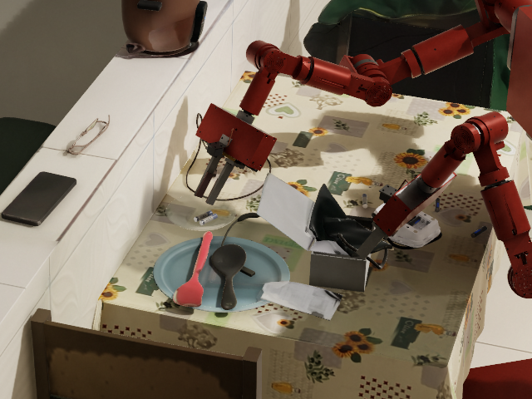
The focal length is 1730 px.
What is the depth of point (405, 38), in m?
4.327
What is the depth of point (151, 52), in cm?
362.5
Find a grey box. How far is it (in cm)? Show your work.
Location: (278, 198)
Edges: (262, 189), (355, 290)
Size in pixels = √((355 - 262)² + (290 - 189)²) = 137 px
Actual size ≈ 26.4 cm
Distance from the camera = focal length · actual size / size in pixels = 1730 · 26.4 / 137 = 333.4 cm
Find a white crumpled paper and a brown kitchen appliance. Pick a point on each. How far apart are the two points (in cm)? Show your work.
White crumpled paper: at (283, 296), depth ≈ 326.1 cm
Brown kitchen appliance: at (153, 27), depth ≈ 357.5 cm
Gap in the image plane ≈ 59.2 cm
Depth gap = 357.5 - 326.1 = 31.4 cm
Total distance = √(gap in the image plane² + depth gap²) = √(59.2² + 31.4²) = 67.0 cm
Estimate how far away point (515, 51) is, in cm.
338.9
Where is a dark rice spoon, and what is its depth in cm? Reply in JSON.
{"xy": [236, 259], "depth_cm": 337.2}
